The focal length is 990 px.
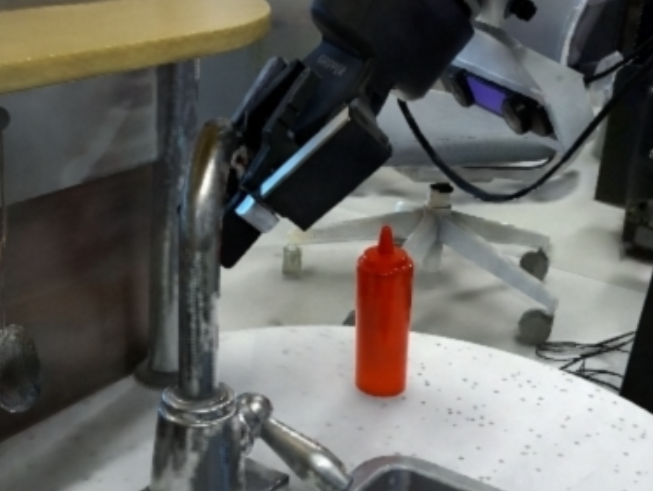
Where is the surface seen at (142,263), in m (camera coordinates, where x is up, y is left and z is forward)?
(-0.012, 0.115, 0.615)

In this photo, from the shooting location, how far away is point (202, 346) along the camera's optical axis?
44.1 centimetres

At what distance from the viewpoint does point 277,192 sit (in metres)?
0.465

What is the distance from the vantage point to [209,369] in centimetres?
44.7

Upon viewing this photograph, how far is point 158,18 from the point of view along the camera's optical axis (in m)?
0.386

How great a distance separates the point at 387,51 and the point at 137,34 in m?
0.159

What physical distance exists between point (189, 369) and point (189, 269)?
0.160 ft

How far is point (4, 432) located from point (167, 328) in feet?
0.377

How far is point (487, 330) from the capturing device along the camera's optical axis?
6.827 ft

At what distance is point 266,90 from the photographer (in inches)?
20.46

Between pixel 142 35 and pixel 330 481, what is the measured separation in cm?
24.2

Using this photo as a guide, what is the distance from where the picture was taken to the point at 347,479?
0.486 m

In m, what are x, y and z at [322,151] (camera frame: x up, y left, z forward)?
(0.042, 0.002, 0.455)

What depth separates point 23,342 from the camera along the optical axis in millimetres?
469
